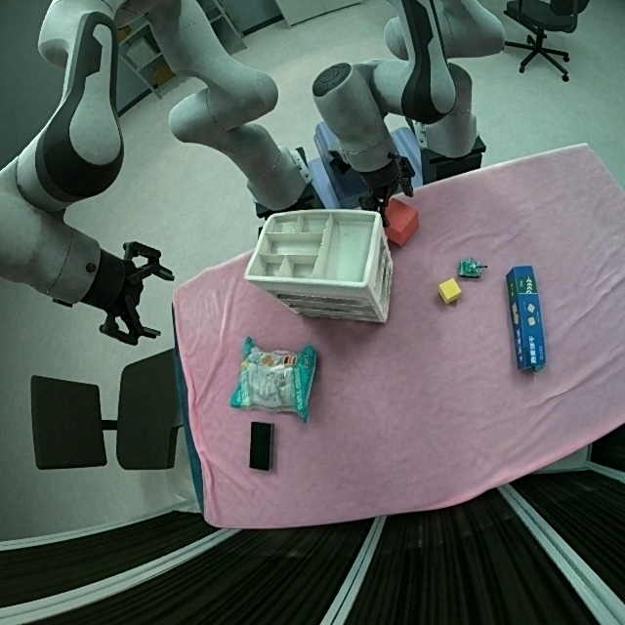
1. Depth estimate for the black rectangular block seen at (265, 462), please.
25.8 inches
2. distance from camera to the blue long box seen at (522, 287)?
21.6 inches
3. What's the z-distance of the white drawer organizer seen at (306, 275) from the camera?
21.8 inches
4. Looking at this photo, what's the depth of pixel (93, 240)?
12.5 inches
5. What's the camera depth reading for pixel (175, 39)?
15.4 inches
